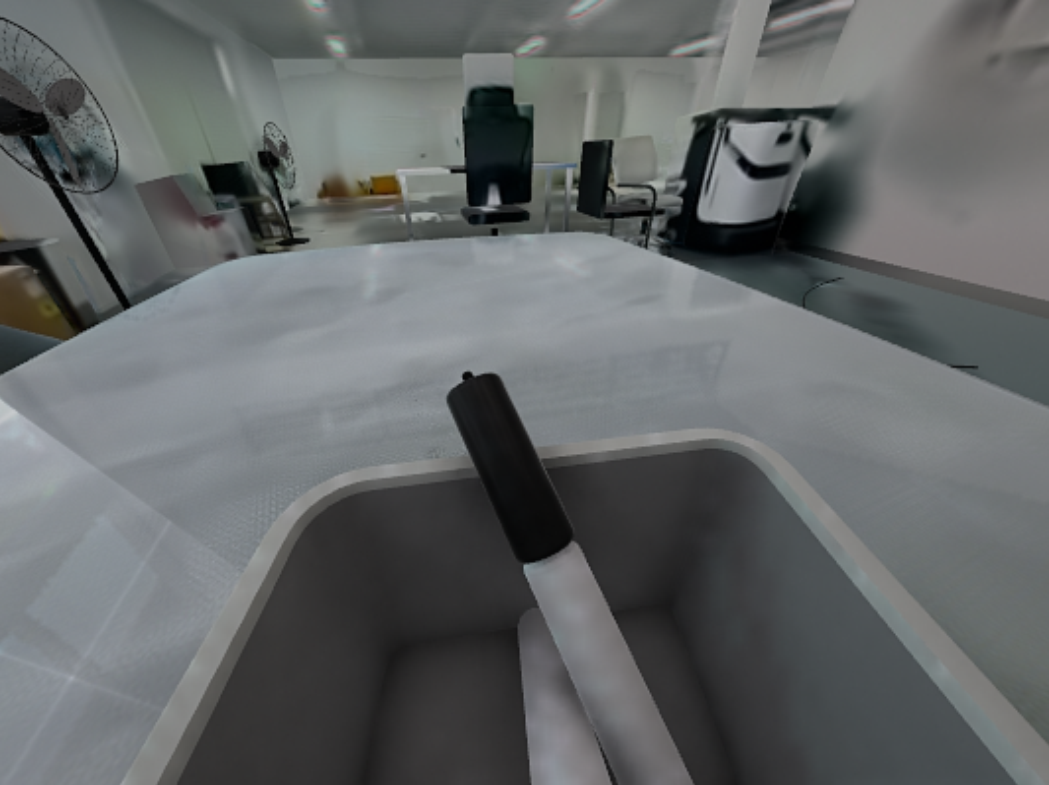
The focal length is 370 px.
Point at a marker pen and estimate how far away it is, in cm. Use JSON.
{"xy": [630, 746], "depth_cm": 6.8}
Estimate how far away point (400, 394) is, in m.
0.25
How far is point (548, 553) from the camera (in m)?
0.07
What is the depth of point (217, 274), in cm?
52.2
